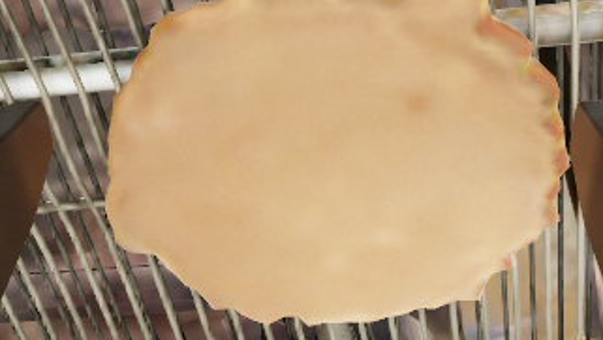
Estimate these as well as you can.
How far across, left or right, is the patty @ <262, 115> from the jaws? left: 1.0 cm
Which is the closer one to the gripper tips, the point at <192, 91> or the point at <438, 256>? the point at <192, 91>
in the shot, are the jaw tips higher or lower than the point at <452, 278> higher
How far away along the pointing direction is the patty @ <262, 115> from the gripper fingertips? about 2.0 cm
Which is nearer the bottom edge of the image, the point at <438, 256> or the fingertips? the point at <438, 256>
